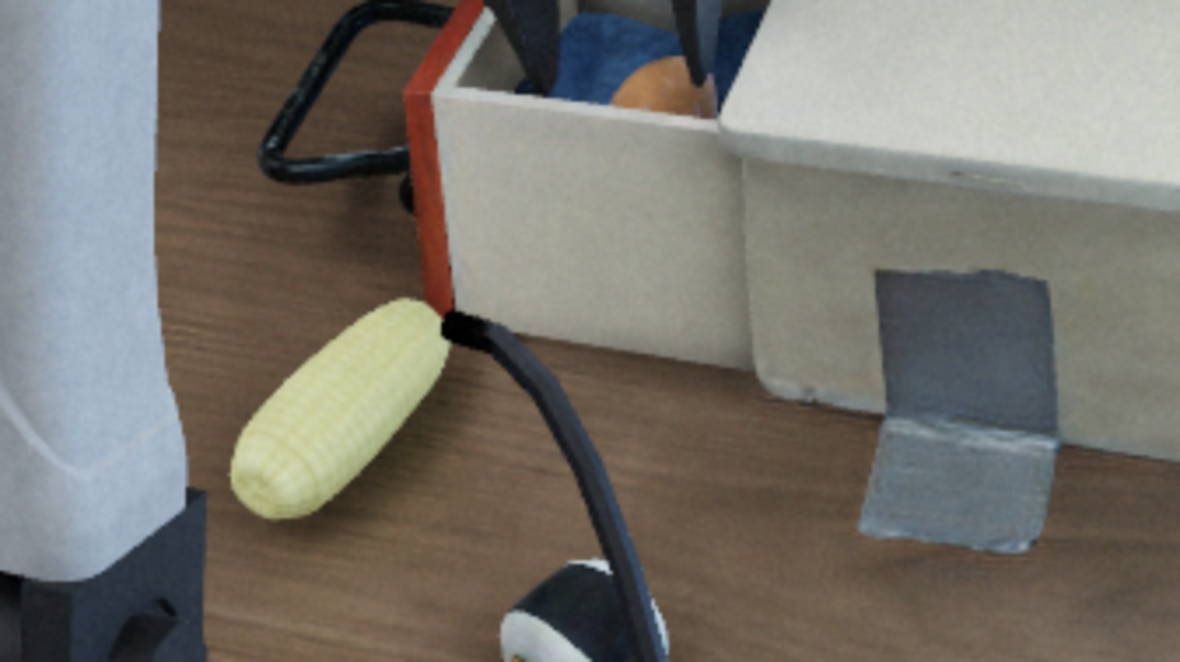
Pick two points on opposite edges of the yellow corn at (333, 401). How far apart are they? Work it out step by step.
True size ≈ 3.2 cm
Opposite edges: (299, 368), (379, 447)
Apparent size = √((379 − 299)² + (447 − 368)²) = 112 px
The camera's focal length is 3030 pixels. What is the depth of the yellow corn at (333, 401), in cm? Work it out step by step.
Depth = focal length × true size ÷ apparent size = 3030 × 3.2 ÷ 112 = 86.6 cm
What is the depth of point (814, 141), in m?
0.819
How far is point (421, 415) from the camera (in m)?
0.901
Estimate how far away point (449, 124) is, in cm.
88.9
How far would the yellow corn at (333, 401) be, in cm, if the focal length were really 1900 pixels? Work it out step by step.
Depth = focal length × true size ÷ apparent size = 1900 × 3.2 ÷ 112 = 54.3 cm
